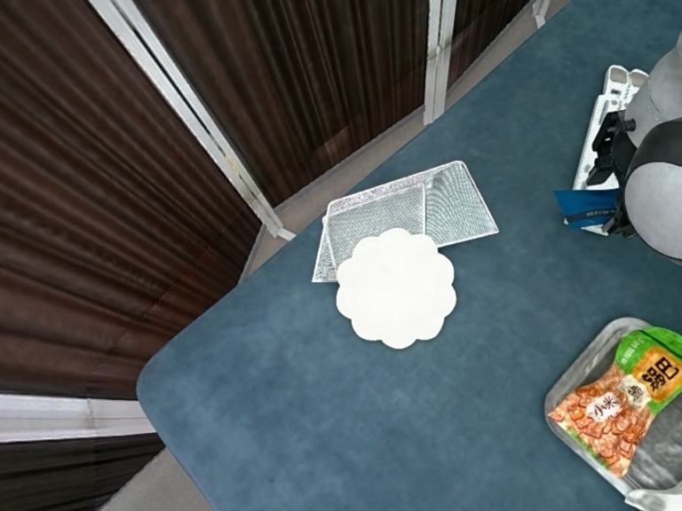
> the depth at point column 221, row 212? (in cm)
Approx. 116.9 cm
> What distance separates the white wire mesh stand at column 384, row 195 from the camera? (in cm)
Approx. 72.1 cm
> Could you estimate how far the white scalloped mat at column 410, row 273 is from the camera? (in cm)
Approx. 67.6 cm
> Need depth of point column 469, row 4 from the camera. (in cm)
Approx. 122.5 cm
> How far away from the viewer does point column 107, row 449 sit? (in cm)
Approx. 101.1 cm
